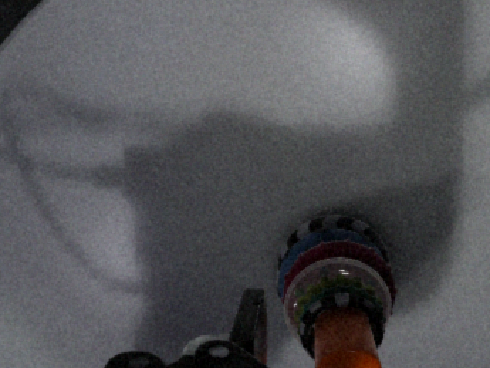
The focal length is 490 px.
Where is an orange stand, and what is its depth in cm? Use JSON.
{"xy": [350, 347], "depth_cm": 27.3}
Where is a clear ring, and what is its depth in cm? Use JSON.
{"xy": [333, 270], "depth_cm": 35.4}
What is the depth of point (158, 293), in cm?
46.5
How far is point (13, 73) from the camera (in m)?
0.409
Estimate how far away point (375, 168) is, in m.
0.439
